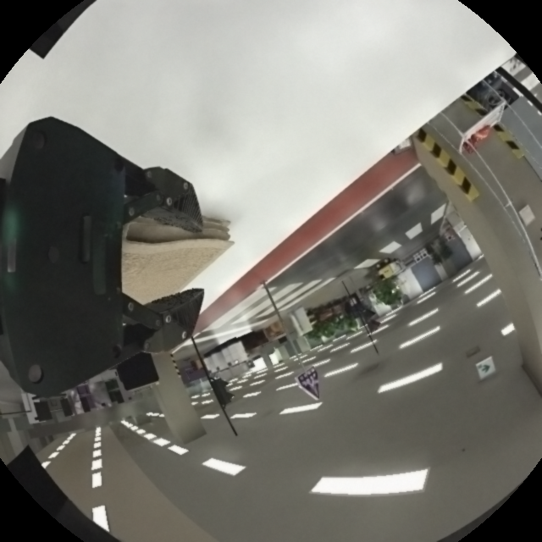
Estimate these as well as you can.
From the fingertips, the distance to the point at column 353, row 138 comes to 25 centimetres.
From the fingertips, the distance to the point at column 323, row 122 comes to 20 centimetres.
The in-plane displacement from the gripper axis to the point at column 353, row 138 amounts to 17 centimetres right and 17 centimetres up.
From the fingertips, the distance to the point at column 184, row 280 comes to 18 centimetres.
